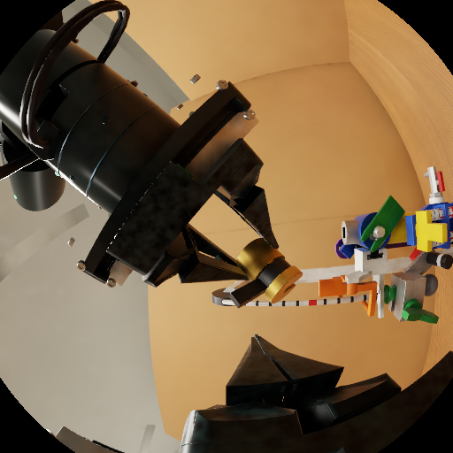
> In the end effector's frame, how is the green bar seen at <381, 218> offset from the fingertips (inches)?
4.4 inches right / 2.7 inches up / 1.2 inches forward
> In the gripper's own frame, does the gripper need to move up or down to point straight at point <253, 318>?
down
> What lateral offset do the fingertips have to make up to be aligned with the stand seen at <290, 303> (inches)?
1.9 inches right
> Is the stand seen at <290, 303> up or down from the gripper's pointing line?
down
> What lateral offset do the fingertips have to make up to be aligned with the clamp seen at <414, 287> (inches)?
6.0 inches right
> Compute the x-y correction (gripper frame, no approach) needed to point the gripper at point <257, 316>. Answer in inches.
2.7 inches right / 7.6 inches down
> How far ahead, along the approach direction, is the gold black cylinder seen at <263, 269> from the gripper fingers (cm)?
2.3 centimetres
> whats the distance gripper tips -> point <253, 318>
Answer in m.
0.426 metres
